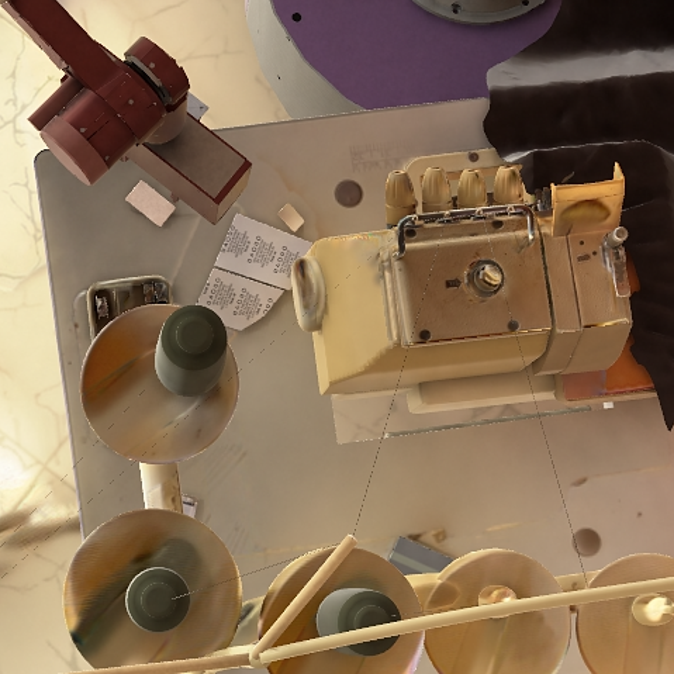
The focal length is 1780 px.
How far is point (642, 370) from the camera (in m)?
1.561
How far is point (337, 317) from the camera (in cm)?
151.1
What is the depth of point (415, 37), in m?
2.210
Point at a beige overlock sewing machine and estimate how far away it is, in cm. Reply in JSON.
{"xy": [590, 344], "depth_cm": 149.0}
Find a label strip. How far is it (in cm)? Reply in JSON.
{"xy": [272, 252], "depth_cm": 165.6}
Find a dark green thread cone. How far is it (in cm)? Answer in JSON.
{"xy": [158, 611], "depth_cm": 123.3}
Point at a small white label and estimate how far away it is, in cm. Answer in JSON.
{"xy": [154, 206], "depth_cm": 165.6}
